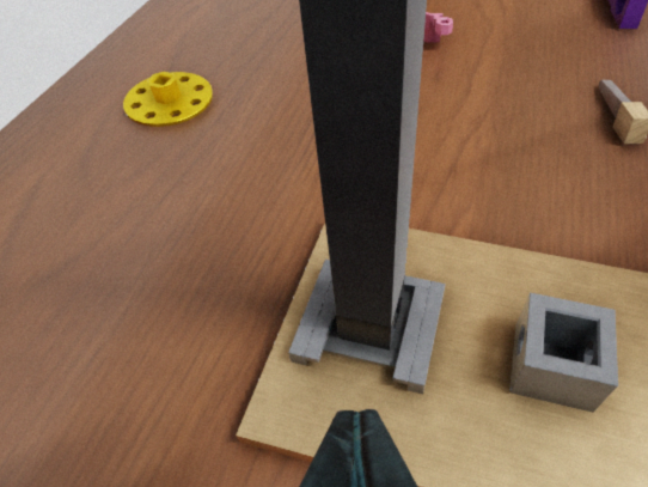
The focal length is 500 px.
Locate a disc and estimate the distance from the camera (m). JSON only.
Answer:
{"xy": [172, 92], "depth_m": 0.403}

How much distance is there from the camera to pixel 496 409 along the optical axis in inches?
8.83

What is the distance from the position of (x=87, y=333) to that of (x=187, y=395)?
0.071 metres

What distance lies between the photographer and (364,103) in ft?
0.449

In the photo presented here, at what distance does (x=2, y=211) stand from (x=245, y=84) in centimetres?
19.8

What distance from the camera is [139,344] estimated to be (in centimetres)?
27.6

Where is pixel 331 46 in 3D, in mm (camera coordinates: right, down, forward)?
(2, -49, 127)

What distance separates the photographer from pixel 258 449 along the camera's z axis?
0.771 feet

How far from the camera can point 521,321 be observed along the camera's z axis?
234 millimetres

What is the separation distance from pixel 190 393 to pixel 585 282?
215mm

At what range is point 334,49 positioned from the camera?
0.127 metres

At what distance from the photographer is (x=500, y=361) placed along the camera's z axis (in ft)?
0.784

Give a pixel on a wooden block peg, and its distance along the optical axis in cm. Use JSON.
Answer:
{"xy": [630, 116], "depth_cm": 33.2}

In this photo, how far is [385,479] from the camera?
66 millimetres

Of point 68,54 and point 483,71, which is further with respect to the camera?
point 68,54

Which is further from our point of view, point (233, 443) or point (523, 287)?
point (523, 287)

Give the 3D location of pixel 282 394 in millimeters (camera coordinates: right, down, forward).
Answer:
(-19, 71, 239)

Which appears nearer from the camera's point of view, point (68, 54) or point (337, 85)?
point (337, 85)

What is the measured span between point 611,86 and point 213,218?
31.1 cm
